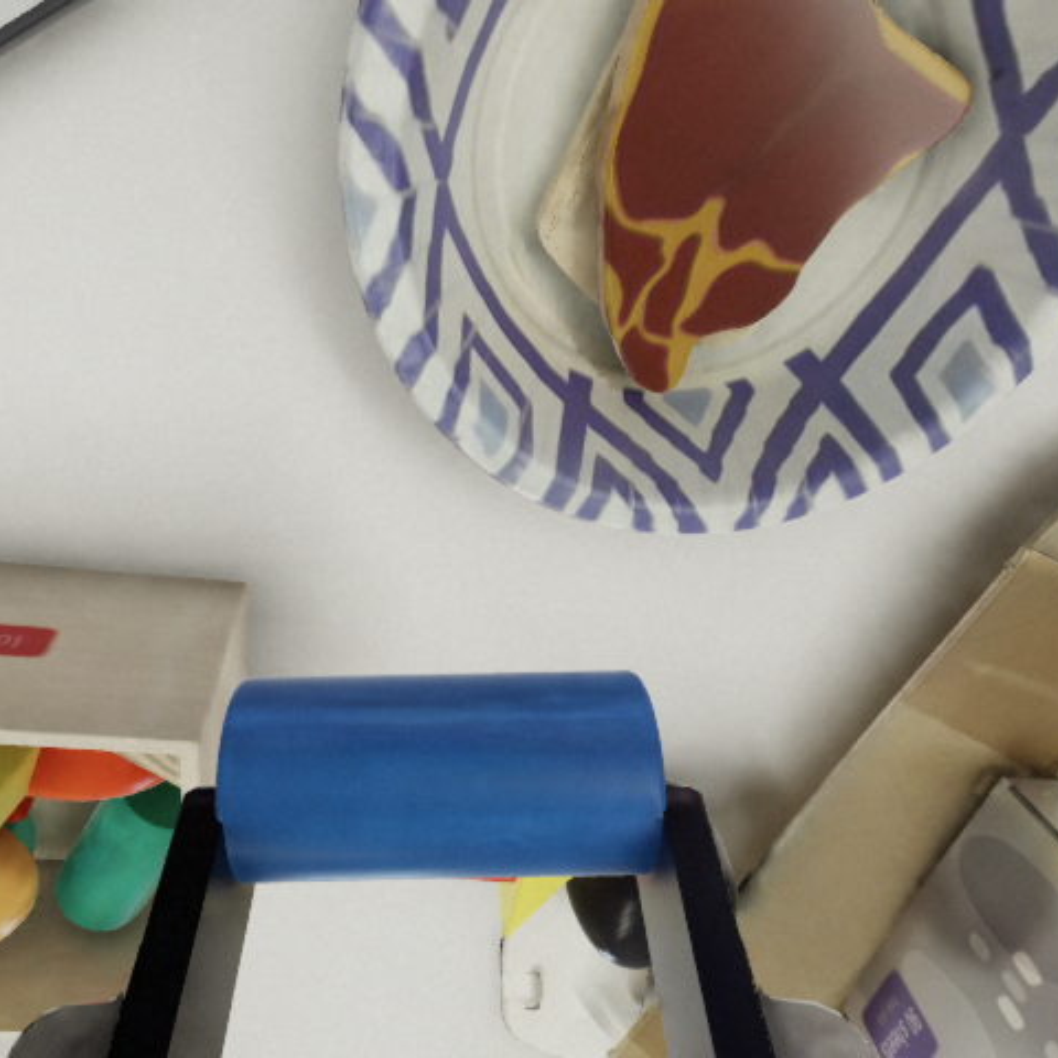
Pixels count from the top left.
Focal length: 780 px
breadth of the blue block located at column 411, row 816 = 2.8 centimetres
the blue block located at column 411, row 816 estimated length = 5.9 centimetres
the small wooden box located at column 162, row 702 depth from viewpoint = 18.0 centimetres
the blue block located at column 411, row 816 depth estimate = 10.2 centimetres
